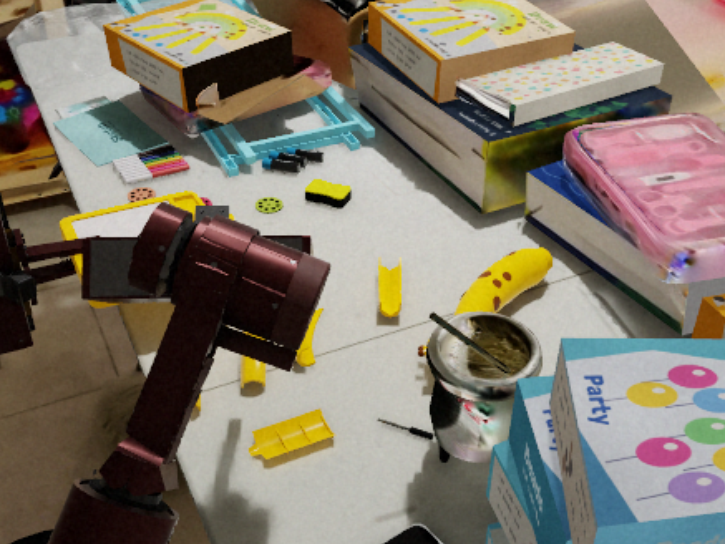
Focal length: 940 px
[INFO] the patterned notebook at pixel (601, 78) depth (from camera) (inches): 45.4
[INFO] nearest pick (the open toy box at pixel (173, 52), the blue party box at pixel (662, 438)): blue party box
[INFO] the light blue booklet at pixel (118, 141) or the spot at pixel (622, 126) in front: spot at pixel (622, 126)
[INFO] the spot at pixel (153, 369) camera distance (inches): 20.0
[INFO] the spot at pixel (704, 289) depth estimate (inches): 36.8
